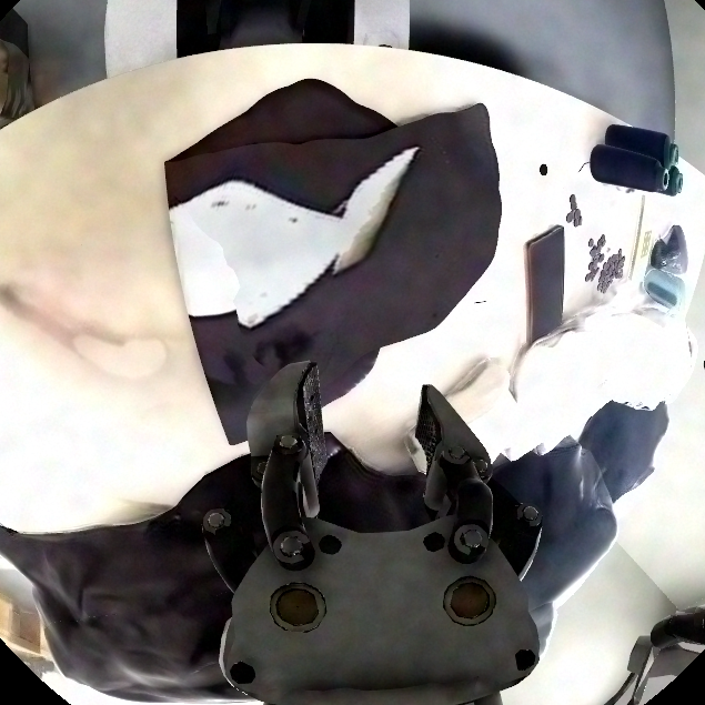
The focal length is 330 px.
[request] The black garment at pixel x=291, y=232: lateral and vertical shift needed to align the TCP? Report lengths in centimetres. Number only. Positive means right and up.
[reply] (-5.4, +4.7)
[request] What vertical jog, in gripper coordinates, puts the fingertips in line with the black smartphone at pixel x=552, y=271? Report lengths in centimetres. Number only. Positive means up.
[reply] -2.0
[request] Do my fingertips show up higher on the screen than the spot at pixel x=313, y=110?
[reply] no
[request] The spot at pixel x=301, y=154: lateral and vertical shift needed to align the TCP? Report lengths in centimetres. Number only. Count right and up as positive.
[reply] (-4.5, +10.4)
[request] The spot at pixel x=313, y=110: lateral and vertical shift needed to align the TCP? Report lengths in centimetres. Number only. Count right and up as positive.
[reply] (-3.7, +13.8)
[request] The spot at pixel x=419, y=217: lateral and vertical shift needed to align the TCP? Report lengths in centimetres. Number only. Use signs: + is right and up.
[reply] (+4.6, +5.2)
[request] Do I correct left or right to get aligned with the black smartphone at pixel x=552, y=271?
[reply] right
